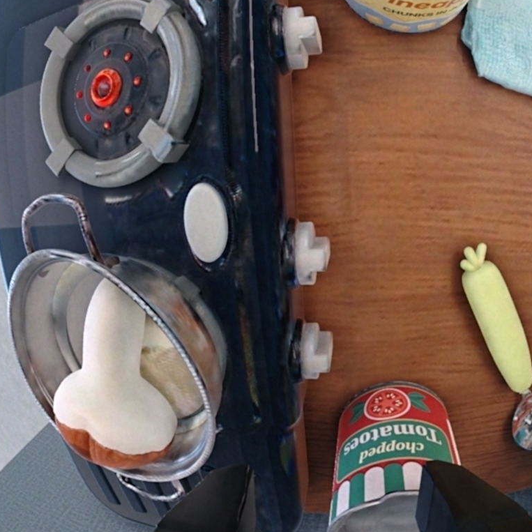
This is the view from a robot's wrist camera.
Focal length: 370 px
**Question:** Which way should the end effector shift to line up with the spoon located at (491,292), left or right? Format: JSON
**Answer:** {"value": "right"}

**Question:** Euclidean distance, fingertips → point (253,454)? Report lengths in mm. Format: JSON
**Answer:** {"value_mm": 89}

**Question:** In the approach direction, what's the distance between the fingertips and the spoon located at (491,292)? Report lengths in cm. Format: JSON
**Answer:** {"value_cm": 6.5}

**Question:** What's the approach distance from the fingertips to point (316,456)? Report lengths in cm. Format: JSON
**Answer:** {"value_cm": 13.2}

